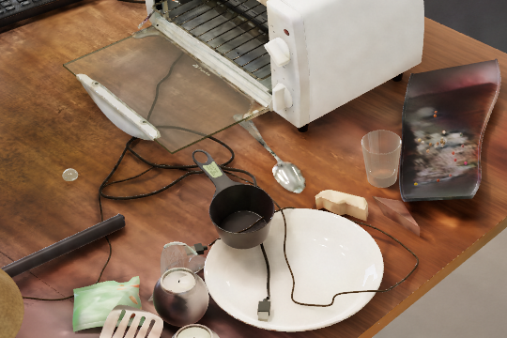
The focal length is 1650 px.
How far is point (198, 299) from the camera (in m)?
1.990
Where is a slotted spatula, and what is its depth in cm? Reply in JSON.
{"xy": [139, 314], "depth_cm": 200.0}
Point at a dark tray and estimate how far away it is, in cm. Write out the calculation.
Location: (466, 101)
Endpoints: (402, 127), (484, 131)
Size in the image = √((484 − 402)² + (131 − 127)²) = 82 px
Actual size ≈ 11.1 cm
Depth = focal length × actual size ÷ size in the image = 1650 × 11.1 ÷ 82 = 223.4 cm
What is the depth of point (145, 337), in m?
2.009
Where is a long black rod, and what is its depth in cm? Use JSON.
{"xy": [46, 257], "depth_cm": 210.6}
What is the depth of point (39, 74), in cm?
245.6
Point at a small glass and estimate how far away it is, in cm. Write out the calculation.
Location: (384, 150)
Endpoints: (381, 129), (381, 187)
Size in the image = 187 − 129 = 58 px
Actual size ≈ 7.7 cm
Depth = focal length × actual size ÷ size in the image = 1650 × 7.7 ÷ 58 = 219.1 cm
